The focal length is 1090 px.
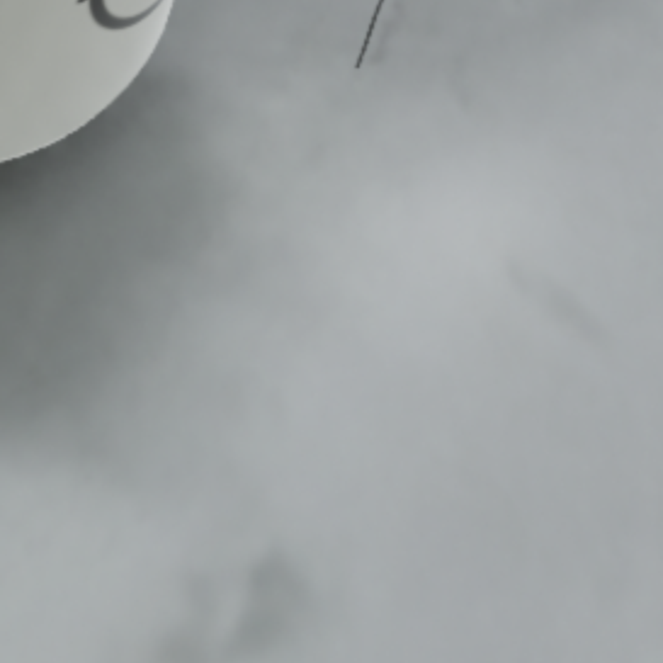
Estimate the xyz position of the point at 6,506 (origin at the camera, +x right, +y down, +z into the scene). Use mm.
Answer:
(-50, 26, 164)

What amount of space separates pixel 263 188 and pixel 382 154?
0.94 inches

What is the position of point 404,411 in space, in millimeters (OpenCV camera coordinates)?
(12, 13, 185)

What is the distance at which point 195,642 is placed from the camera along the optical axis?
166mm

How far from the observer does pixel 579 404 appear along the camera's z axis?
19.5 centimetres

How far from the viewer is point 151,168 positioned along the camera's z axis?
0.186 m

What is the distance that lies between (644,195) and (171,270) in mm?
93

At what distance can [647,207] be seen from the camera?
0.211m

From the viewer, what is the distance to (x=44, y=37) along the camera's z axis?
0.120 meters

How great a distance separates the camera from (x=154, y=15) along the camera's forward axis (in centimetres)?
14.3

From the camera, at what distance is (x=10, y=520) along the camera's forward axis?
16.3cm

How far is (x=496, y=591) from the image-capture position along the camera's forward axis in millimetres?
181

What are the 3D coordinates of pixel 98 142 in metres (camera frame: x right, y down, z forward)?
(-0.040, -0.033, 0.184)

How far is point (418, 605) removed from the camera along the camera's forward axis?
0.580ft
